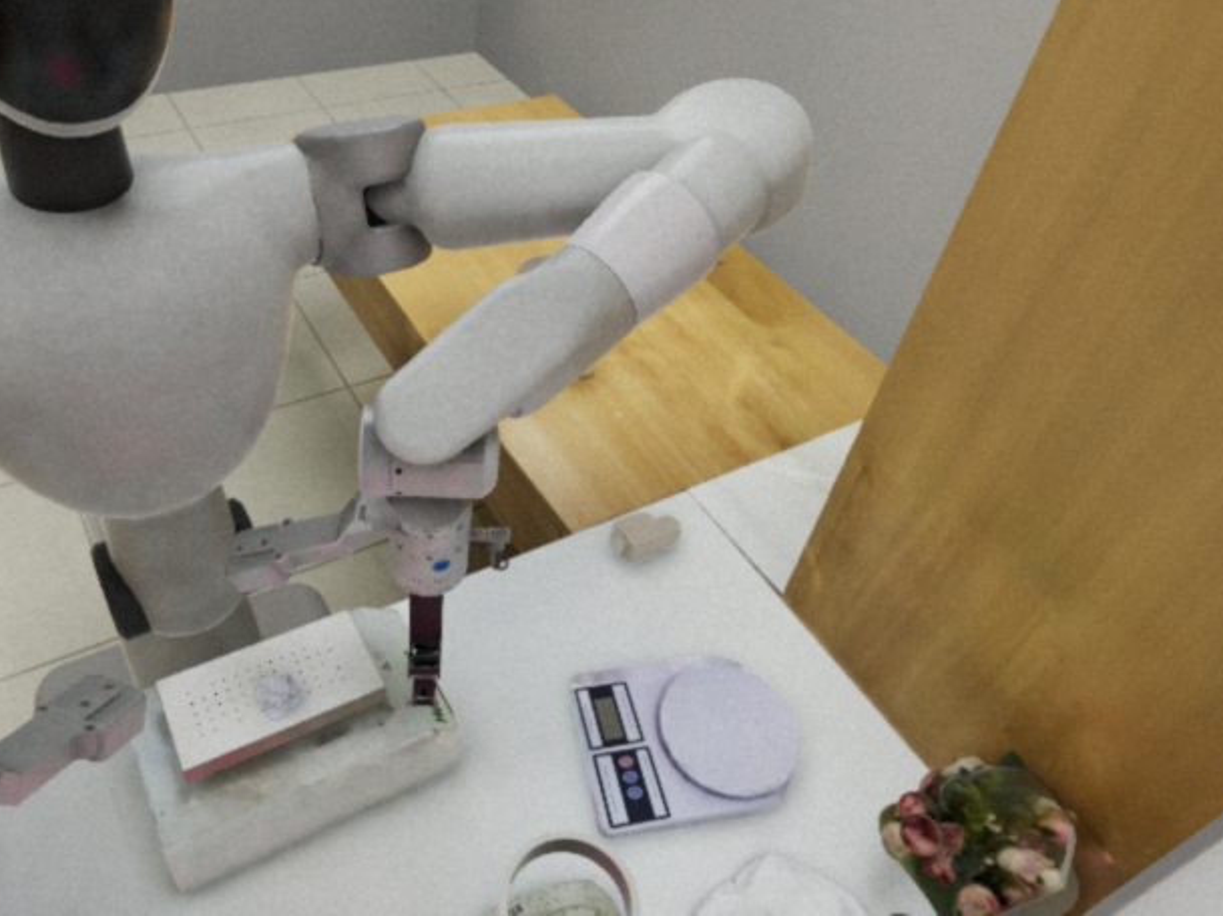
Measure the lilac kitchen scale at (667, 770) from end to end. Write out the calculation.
Actual span ≈ 21.6 cm
Edges: (584, 757), (796, 724)
Span in pixels = √((796 − 584)² + (757 − 724)²) = 215 px
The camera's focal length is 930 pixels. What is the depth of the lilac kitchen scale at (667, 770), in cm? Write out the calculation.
Depth = focal length × actual span ÷ span in pixels = 930 × 21.6 ÷ 215 = 93.4 cm
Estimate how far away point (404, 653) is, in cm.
89.6
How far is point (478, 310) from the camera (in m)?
0.58
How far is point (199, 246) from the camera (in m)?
0.66
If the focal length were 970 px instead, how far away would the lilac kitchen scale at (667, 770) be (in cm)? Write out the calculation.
Depth = focal length × actual span ÷ span in pixels = 970 × 21.6 ÷ 215 = 97.5 cm
